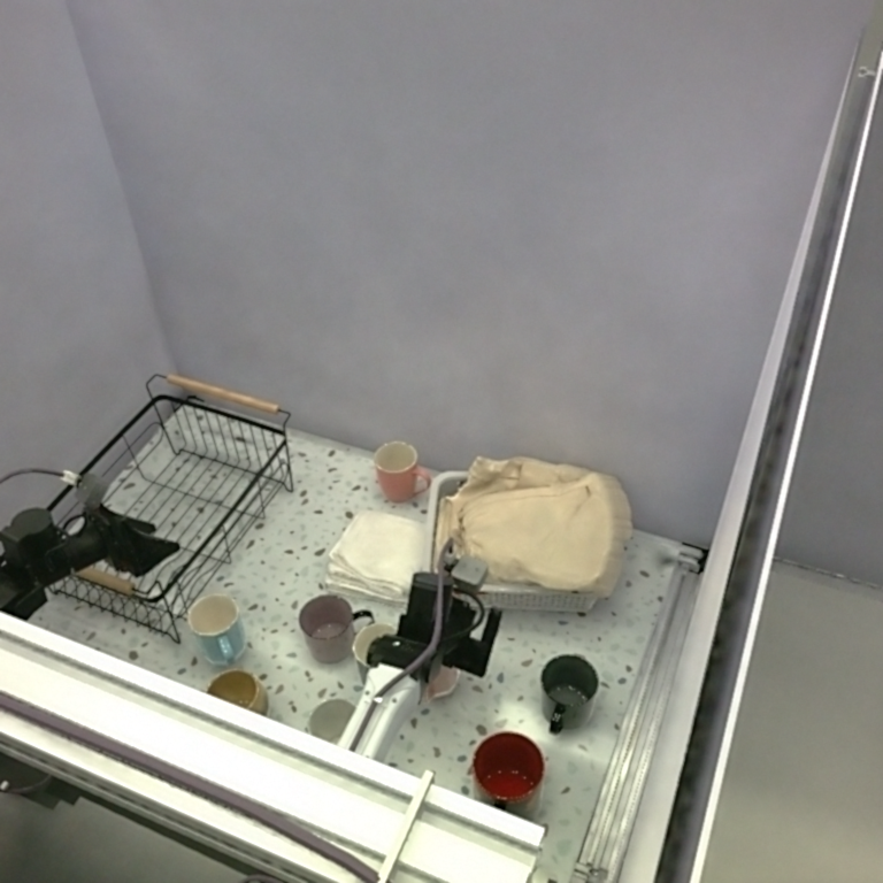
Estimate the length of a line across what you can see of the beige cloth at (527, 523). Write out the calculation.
Real span ≈ 34.3 cm
Edge pixels: (439, 511), (629, 538)
Span in the image = √((629 − 439)² + (538 − 511)²) = 192 px
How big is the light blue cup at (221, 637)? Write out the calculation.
Real span ≈ 12.6 cm
Edge pixels: (205, 596), (233, 665)
Span in the image = √((233 − 205)² + (665 − 596)²) = 74 px
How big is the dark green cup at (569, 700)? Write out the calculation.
Real span ≈ 11.7 cm
Edge pixels: (569, 654), (569, 730)
Span in the image = 730 − 654 = 76 px
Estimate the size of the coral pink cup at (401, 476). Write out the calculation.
Real span ≈ 11.7 cm
Edge pixels: (386, 443), (412, 497)
Span in the image = √((412 − 386)² + (497 − 443)²) = 60 px
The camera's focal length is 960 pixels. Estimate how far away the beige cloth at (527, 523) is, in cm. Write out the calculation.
Depth = focal length × real span ÷ span in the image = 960 × 34.3 ÷ 192 = 171.5 cm
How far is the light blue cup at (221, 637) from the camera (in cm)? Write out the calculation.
Depth = focal length × real span ÷ span in the image = 960 × 12.6 ÷ 74 = 163.5 cm
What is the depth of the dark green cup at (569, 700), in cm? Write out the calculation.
Depth = focal length × real span ÷ span in the image = 960 × 11.7 ÷ 76 = 147.8 cm
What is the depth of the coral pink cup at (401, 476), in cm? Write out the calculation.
Depth = focal length × real span ÷ span in the image = 960 × 11.7 ÷ 60 = 187.2 cm
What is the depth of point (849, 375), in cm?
144.3
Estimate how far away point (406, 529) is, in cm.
178.5
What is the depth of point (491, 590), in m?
1.594
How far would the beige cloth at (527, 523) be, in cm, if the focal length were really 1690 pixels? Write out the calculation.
Depth = focal length × real span ÷ span in the image = 1690 × 34.3 ÷ 192 = 301.9 cm
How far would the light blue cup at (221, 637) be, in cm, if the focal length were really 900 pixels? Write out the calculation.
Depth = focal length × real span ÷ span in the image = 900 × 12.6 ÷ 74 = 153.2 cm
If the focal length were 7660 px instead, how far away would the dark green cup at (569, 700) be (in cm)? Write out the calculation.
Depth = focal length × real span ÷ span in the image = 7660 × 11.7 ÷ 76 = 1179.2 cm
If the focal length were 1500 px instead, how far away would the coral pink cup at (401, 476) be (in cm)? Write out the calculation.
Depth = focal length × real span ÷ span in the image = 1500 × 11.7 ÷ 60 = 292.5 cm
